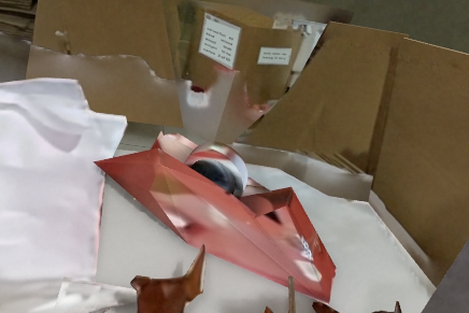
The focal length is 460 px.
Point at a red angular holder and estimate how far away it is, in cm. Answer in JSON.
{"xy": [168, 175], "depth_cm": 52.9}
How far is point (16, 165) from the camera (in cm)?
56.3
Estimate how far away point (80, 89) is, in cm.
77.2
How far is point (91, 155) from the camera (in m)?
0.629
